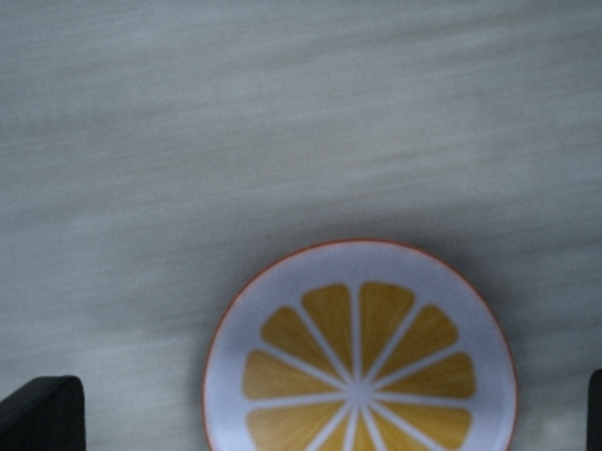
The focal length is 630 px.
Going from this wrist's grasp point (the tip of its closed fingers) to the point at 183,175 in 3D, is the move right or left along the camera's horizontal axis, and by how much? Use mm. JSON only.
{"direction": "left", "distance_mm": 27}

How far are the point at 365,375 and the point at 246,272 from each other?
0.095 ft

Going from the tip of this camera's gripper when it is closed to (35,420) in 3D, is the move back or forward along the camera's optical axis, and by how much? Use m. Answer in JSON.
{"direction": "back", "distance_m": 0.022}

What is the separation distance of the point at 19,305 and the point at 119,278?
0.78 inches

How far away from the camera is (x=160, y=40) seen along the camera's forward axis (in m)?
0.12

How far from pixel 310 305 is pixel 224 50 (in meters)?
0.05

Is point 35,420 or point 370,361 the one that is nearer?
point 35,420

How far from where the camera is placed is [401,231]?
116 millimetres

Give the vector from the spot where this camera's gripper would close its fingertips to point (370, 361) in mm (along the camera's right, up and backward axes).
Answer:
(7, 5, -18)

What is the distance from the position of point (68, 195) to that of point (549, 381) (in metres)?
0.10

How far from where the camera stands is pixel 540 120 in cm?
11.4

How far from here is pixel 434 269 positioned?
11.2cm

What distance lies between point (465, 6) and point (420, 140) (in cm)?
2.5

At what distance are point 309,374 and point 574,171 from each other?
61mm

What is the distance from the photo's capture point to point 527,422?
0.385 feet

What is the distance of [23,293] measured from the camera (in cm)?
12.1

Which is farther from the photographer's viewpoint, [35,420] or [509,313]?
[509,313]

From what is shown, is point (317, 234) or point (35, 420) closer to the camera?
point (35, 420)

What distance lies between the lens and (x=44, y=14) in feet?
0.38

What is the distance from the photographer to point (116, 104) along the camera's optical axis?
0.12 meters

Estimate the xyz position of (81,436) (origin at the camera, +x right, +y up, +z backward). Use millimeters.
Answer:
(-30, -28, -86)

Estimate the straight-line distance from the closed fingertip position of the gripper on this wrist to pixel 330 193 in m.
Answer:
0.04

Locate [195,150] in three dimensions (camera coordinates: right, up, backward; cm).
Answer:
(-2.0, 1.4, -11.7)

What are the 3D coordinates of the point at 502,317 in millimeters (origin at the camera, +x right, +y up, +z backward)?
(38, -17, -116)

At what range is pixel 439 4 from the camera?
4.45 inches
